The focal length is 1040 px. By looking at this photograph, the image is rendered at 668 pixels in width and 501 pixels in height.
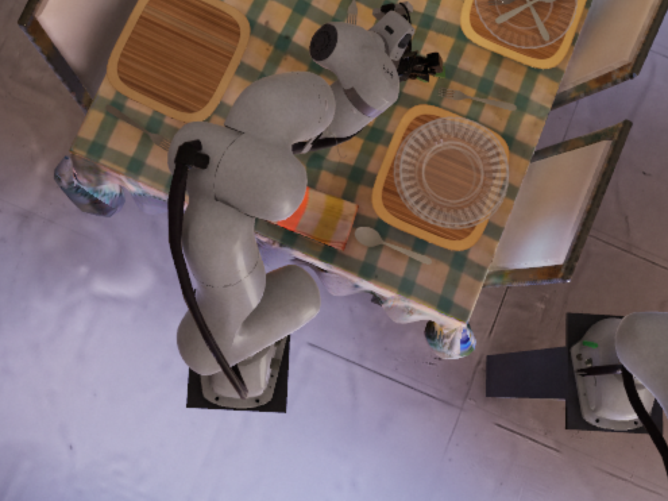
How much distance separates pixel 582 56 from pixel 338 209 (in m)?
0.631

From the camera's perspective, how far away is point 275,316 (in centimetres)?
172.3

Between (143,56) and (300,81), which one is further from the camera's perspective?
(143,56)

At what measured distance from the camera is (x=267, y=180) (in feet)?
4.808

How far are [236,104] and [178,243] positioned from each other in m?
0.225

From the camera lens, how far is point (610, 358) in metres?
2.075

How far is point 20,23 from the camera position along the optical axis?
1.853 meters

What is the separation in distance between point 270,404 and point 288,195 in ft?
2.365

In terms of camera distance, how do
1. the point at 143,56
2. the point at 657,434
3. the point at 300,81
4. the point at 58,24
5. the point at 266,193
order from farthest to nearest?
the point at 143,56
the point at 58,24
the point at 657,434
the point at 300,81
the point at 266,193

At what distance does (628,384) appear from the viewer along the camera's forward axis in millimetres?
1947

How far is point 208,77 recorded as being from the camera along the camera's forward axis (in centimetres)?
217.2

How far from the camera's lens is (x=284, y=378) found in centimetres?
209.4

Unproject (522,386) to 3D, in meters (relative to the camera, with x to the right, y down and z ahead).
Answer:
(0.460, 0.332, 2.598)

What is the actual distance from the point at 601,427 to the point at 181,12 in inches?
47.99

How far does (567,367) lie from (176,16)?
1.094 m

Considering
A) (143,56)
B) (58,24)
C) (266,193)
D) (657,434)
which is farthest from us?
(143,56)

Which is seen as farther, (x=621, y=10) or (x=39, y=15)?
(x=621, y=10)

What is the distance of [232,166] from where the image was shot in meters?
1.483

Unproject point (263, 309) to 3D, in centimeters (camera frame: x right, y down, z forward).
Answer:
(-11.6, 9.7, 171.9)

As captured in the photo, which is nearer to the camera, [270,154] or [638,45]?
[270,154]

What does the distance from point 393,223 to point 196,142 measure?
76.1 centimetres

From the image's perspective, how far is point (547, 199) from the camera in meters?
2.132

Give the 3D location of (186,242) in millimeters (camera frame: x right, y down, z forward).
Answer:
(-217, -12, 1528)
